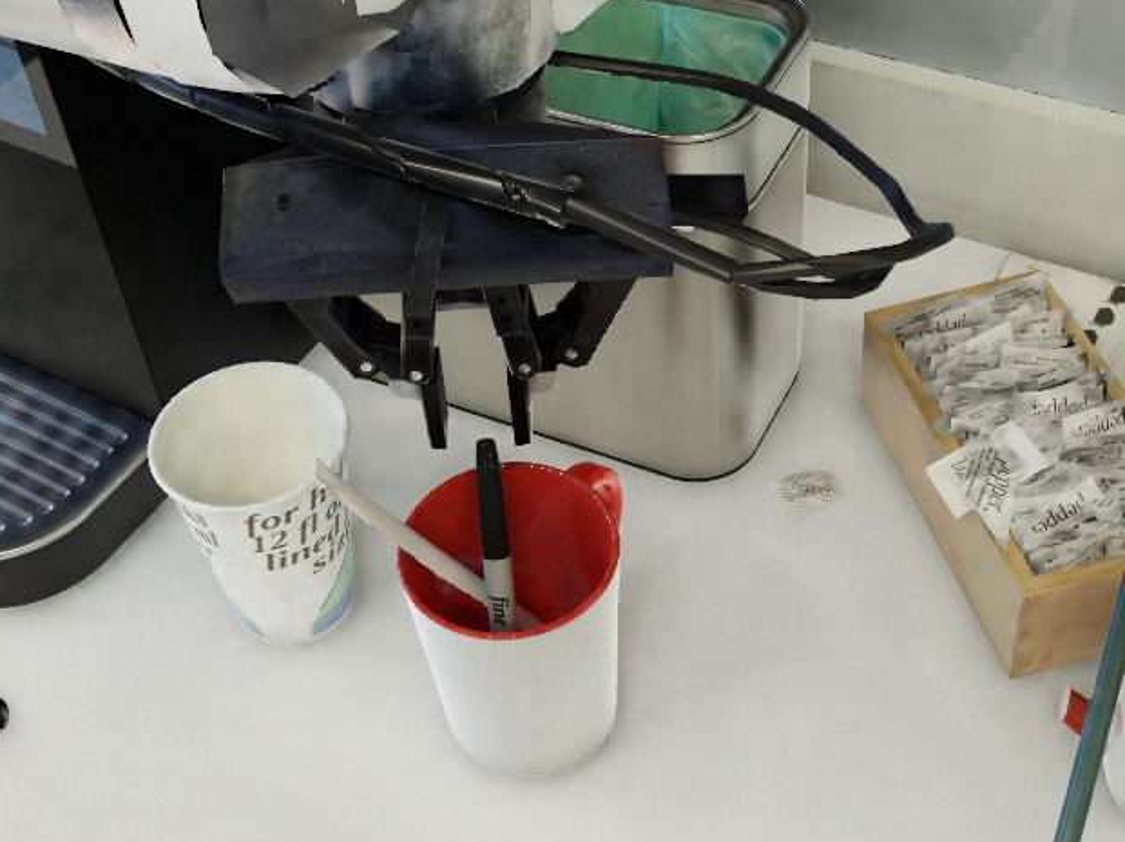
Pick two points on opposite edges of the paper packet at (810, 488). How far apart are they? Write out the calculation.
Physical size: about 2.9 cm
Edges: (782, 498), (838, 479)
Apparent size = sqrt((838 - 782)^2 + (498 - 479)^2) = 59 px
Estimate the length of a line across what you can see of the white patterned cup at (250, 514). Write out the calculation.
Physical size: about 13.1 cm
Edges: (246, 364), (255, 637)
Apparent size = sqrt((255 - 246)^2 + (637 - 364)^2) = 273 px
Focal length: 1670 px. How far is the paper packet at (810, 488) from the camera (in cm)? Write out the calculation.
Depth = focal length * physical size / apparent size = 1670 * 2.9 / 59 = 82.1 cm
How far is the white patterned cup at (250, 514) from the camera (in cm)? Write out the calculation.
Depth = focal length * physical size / apparent size = 1670 * 13.1 / 273 = 80.1 cm
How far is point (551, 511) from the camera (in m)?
0.708
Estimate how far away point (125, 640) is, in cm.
80.1
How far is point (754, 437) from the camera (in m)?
0.823
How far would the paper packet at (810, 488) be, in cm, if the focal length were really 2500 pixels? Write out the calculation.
Depth = focal length * physical size / apparent size = 2500 * 2.9 / 59 = 122.9 cm
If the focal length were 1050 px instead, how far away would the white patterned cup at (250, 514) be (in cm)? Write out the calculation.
Depth = focal length * physical size / apparent size = 1050 * 13.1 / 273 = 50.4 cm
